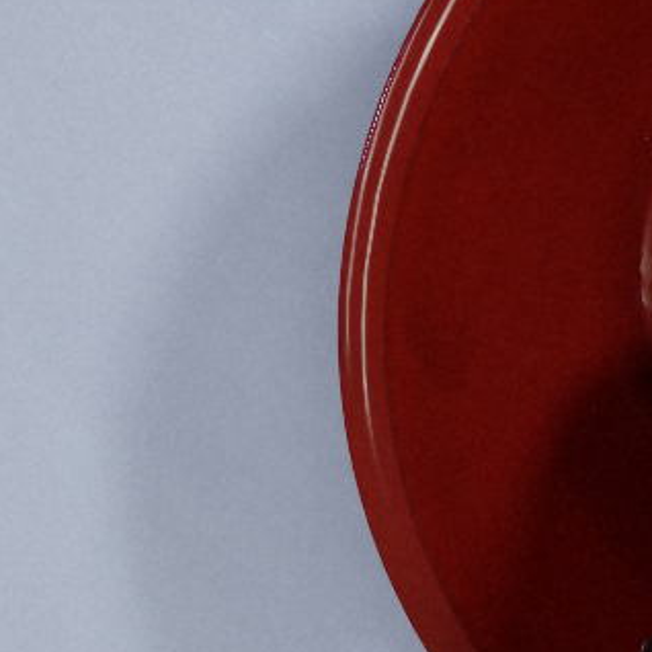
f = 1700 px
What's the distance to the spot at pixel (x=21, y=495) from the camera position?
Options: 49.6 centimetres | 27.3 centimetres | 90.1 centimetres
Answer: 27.3 centimetres
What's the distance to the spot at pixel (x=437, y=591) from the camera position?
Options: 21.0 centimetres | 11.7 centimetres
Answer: 21.0 centimetres
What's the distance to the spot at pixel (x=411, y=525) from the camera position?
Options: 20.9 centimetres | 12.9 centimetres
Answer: 20.9 centimetres
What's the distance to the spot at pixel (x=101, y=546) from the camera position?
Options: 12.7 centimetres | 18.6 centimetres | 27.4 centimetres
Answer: 27.4 centimetres
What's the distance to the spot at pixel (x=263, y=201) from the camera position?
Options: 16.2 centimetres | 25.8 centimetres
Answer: 25.8 centimetres
